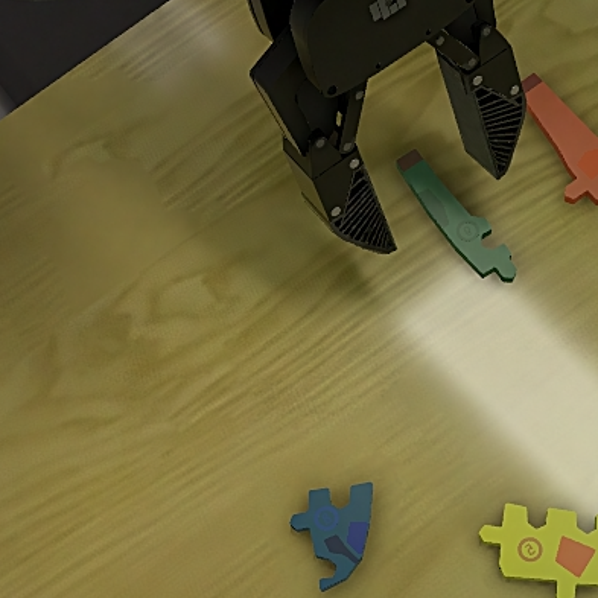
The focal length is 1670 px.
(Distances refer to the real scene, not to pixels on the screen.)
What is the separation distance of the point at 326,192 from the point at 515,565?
0.190 metres

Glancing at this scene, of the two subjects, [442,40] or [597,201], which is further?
[597,201]

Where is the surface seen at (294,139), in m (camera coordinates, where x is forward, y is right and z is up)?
(0.688, -0.002, 0.066)

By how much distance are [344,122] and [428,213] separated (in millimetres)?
134

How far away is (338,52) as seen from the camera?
0.645 meters

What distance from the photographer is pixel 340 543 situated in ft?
2.490

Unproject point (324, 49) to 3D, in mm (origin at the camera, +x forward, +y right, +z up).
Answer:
(640, 10, 96)

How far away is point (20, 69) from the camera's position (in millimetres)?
1411

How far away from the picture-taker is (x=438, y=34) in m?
0.684

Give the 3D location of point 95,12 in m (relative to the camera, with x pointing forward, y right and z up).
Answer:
(1.420, -0.173, 0.243)

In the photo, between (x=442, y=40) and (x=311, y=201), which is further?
(x=311, y=201)

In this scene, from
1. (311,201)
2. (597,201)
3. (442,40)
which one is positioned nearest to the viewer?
(442,40)

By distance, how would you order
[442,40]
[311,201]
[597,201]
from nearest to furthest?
[442,40] → [311,201] → [597,201]

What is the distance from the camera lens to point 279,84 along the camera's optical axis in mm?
665

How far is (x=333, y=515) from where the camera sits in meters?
0.763

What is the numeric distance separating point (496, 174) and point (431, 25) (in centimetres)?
11.8

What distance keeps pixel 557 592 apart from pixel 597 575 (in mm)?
19

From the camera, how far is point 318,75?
64.7cm

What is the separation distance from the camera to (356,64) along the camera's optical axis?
25.74 inches

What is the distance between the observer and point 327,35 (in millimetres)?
637

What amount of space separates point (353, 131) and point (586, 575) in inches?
8.92
